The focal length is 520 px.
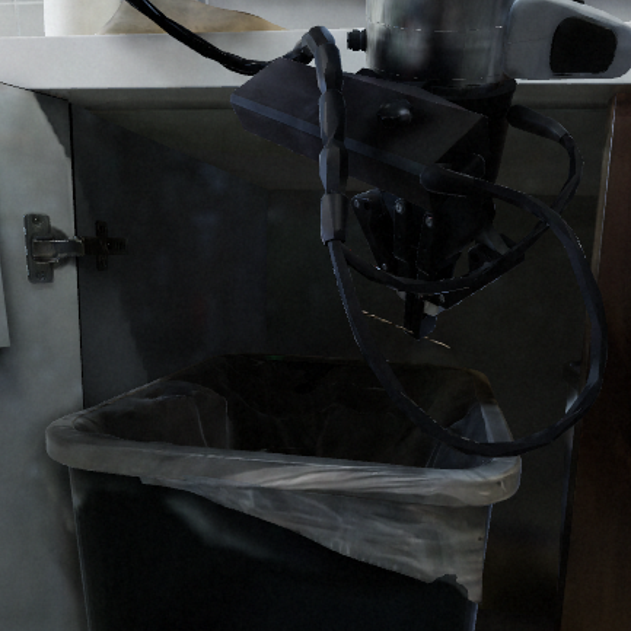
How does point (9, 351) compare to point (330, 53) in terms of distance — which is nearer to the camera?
point (330, 53)

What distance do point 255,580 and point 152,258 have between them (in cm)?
37.1

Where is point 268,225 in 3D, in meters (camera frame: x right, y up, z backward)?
(-0.087, 0.174, -1.035)

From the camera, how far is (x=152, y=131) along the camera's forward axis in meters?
0.570

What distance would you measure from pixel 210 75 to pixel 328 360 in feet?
1.456

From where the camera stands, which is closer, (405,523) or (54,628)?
(405,523)

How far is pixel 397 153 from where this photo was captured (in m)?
0.203

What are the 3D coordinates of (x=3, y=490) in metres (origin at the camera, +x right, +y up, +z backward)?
(-0.262, -0.148, -0.455)

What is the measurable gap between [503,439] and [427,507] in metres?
0.107

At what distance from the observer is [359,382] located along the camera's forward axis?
0.754 meters

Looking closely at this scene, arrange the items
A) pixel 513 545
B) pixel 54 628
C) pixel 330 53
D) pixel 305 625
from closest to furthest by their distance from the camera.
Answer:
pixel 330 53 → pixel 305 625 → pixel 54 628 → pixel 513 545

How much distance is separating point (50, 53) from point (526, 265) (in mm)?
785

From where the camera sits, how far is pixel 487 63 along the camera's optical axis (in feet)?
0.795

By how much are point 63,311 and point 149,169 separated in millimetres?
204

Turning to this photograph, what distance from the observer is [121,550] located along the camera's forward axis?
17.50 inches

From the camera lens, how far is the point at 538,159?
61.1cm

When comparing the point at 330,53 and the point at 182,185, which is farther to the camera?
the point at 182,185

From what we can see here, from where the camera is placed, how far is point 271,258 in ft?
3.414

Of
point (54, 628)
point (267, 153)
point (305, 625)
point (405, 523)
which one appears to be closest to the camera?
point (405, 523)

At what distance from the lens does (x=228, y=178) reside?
0.832 m

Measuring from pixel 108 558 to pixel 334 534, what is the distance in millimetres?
207

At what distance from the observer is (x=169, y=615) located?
17.53 inches

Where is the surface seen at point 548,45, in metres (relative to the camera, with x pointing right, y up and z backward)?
(0.109, 0.125, -0.242)
